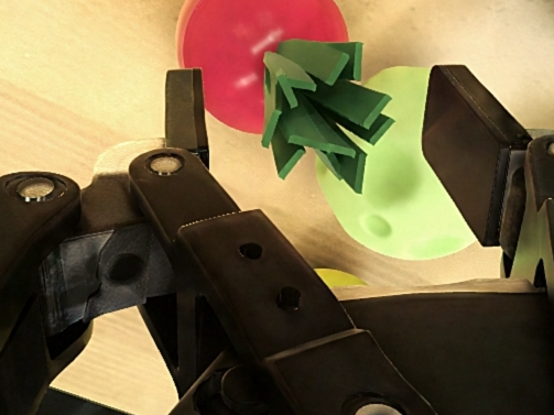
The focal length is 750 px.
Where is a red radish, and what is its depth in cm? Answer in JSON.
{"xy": [239, 43], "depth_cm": 20.3}
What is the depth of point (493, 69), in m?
0.28
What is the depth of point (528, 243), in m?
0.11
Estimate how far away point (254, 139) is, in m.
0.28
